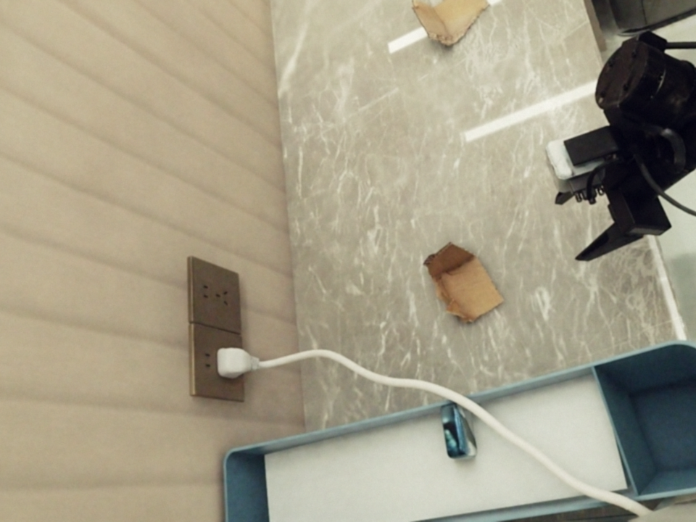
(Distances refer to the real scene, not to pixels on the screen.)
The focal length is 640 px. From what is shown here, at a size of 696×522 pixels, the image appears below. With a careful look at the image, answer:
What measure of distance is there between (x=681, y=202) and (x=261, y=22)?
1075 mm

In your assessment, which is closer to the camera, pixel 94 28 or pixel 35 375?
pixel 35 375

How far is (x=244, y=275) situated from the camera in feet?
2.932

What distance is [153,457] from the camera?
668mm

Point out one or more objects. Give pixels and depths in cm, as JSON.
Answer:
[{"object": "white cable", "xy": [438, 391], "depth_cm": 62.5}, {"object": "wall sockets", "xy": [214, 314], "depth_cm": 79.8}, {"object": "blue storage box", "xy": [657, 412], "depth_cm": 68.5}, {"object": "white wall plug", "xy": [235, 360], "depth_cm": 77.5}]

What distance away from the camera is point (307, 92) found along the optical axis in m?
1.086

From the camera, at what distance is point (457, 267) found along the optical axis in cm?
84.9

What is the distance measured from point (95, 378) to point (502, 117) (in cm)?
60.8

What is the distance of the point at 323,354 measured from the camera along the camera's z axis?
774mm

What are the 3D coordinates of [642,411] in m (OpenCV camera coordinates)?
(0.318, 0.162, 0.693)

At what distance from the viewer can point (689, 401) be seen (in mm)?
672

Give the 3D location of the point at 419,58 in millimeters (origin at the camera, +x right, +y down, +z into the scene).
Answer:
(109, -309, 981)

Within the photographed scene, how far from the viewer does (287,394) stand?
0.903 m

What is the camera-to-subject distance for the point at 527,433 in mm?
610

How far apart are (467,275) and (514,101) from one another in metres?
0.249

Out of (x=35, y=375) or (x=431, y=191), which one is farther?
(x=431, y=191)

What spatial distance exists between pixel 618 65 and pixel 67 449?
22.85 inches

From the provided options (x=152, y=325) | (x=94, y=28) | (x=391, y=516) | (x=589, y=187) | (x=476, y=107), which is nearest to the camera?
(x=589, y=187)
